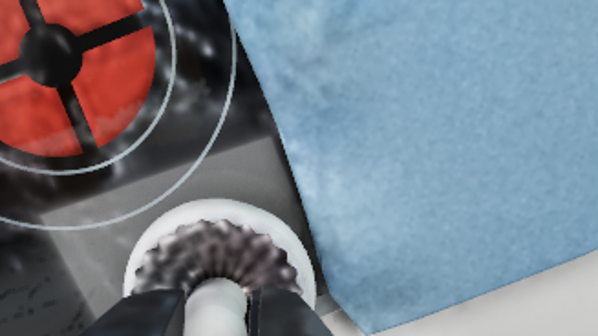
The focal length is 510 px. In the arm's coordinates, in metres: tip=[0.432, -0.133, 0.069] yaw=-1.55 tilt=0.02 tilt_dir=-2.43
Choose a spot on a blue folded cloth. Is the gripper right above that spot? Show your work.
Blue folded cloth: pixel (556, 105)
Spot straight below the gripper: (217, 307)
Offset right in the image ~ 0.082 m
Offset up in the image ~ 0.047 m
Image right, in the arm's axes = (cos(yaw), sin(yaw)) = (cos(-1.55), sin(-1.55)) = (0.021, -1.000)
Image up, in the arm's axes = (-sin(yaw), cos(yaw)) = (1.000, 0.021)
Move = offset right * image right + offset up * image up = 0.082 * (0.021, -1.000) + 0.047 * (1.000, 0.021) = (0.049, -0.081) m
Target = tip + move = (0.432, -0.133) + (0.049, -0.081) = (0.481, -0.214) m
Distance to move = sqrt(0.049**2 + (-0.081)**2) = 0.095 m
Lined up (within 0.02 m)? 0.095 >= 0.02, so no
